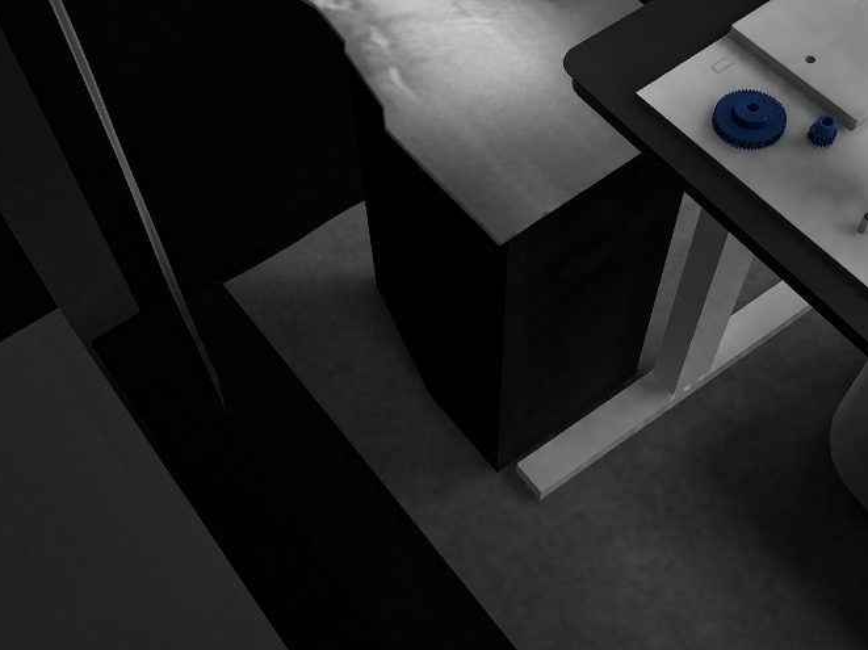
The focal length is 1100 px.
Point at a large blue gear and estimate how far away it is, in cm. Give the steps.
Position in the image: (742, 128)
Edge pixels: (714, 107), (783, 131)
Size in pixels = √((783 - 714)² + (131 - 107)²) = 73 px
Physical size ≈ 6.2 cm
Distance from the camera = focal length × physical size / size in pixels = 1100 × 6.2 / 73 = 93.4 cm
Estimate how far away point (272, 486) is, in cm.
177.9
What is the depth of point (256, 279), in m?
2.00
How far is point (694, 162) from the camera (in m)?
0.96
